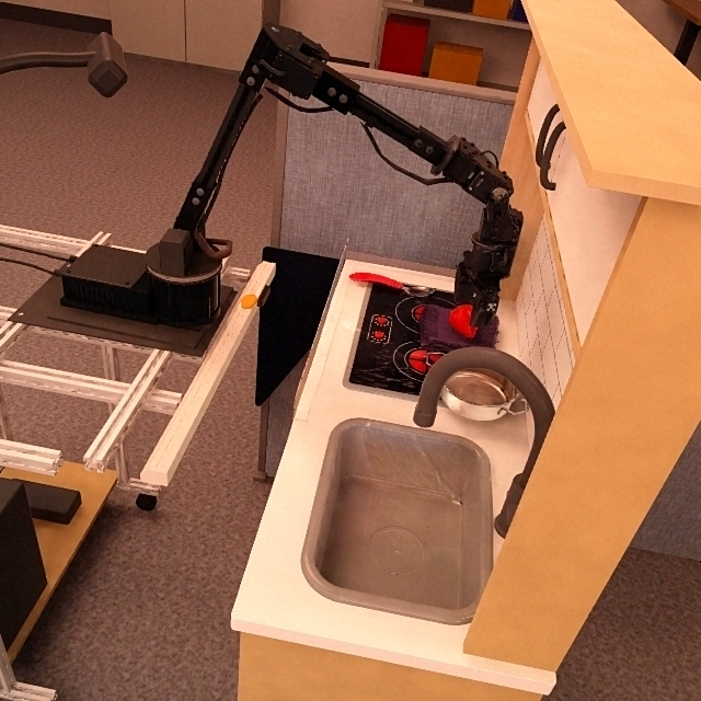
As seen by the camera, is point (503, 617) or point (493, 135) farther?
point (493, 135)

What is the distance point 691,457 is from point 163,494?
3.608 feet

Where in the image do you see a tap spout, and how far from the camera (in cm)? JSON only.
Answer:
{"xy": [530, 390], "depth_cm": 60.0}

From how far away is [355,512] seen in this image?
2.534 feet

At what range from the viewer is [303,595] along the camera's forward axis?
607 mm

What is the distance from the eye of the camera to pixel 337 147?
109.0 cm

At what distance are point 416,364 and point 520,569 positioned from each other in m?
0.419

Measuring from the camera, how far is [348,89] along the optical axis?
0.722 metres

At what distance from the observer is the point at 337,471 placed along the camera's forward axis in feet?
2.534

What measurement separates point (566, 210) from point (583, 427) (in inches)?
8.45

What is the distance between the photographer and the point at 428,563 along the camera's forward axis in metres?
0.728

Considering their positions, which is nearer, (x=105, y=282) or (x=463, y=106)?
(x=105, y=282)

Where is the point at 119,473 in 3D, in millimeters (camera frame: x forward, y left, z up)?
(1385, 470, -251)

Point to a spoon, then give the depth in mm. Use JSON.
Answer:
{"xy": [394, 284], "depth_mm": 1038}

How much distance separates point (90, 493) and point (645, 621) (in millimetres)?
1148

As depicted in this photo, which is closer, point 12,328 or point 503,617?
point 503,617

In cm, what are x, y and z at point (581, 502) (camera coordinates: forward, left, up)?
(45.8, -15.6, -10.2)

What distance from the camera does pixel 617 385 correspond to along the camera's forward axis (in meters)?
0.400

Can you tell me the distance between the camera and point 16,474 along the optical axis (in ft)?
4.497
